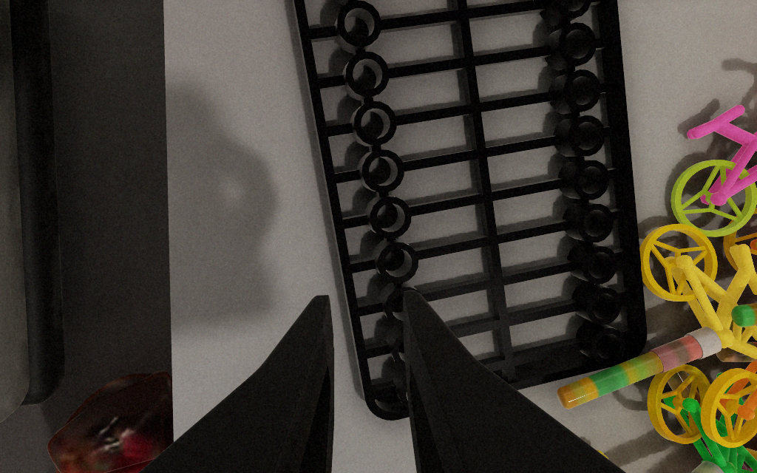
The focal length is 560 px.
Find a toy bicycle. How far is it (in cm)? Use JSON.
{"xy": [666, 359], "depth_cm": 19.2}
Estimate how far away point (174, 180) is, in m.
0.173
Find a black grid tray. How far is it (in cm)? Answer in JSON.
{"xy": [605, 355], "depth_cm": 20.0}
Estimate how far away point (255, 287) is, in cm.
18.2
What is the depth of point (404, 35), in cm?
18.0
